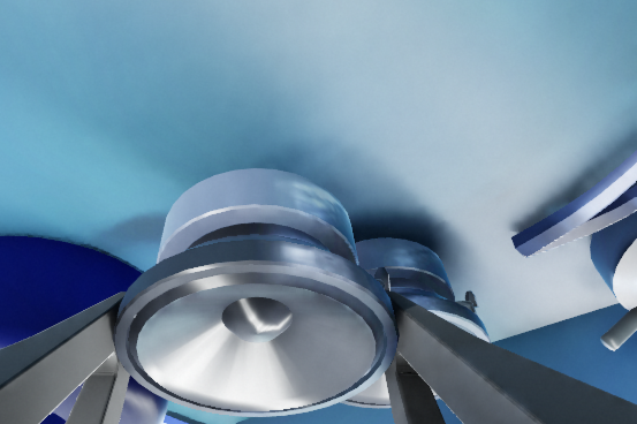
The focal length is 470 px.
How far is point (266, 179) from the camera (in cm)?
10.7
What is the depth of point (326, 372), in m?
0.110
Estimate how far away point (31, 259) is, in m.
0.156
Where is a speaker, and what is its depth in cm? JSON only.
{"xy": [282, 255], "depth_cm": 8.3}
